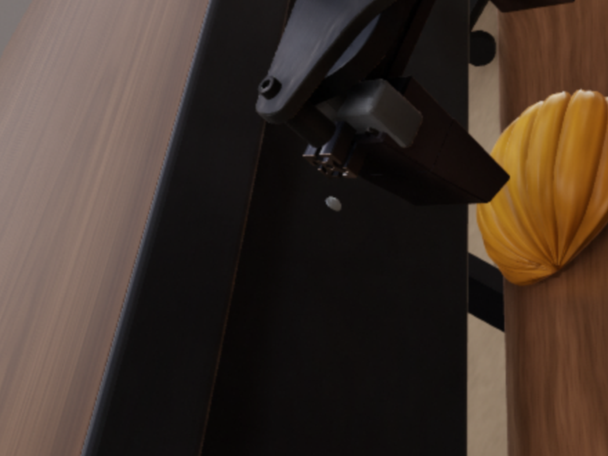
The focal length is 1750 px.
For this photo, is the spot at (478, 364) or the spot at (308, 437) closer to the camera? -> spot at (308, 437)
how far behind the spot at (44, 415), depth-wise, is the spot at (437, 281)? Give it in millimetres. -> 164
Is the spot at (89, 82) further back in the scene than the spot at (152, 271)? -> Yes
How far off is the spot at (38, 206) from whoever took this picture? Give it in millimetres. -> 656
